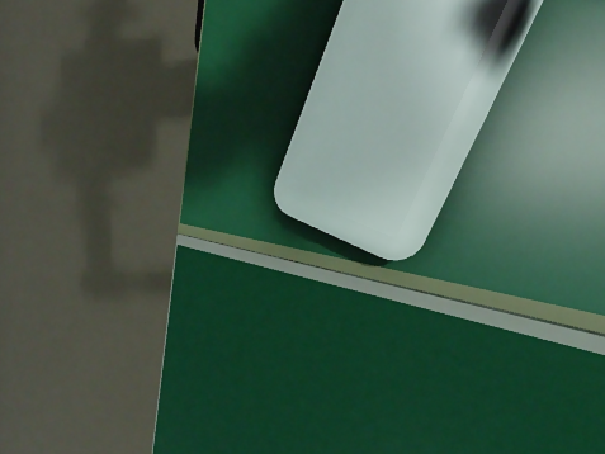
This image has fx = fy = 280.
Measured in 3D, the distance from the spot at (316, 304) to the white rounded block near (409, 60) is 12 cm.
From the viewpoint of this photo, the spot at (421, 107) is 10 cm away.
The white rounded block near (409, 60) appears at a camera distance of 11 cm.
The spot at (558, 393) lies at a distance from the spot at (400, 171) of about 11 cm.
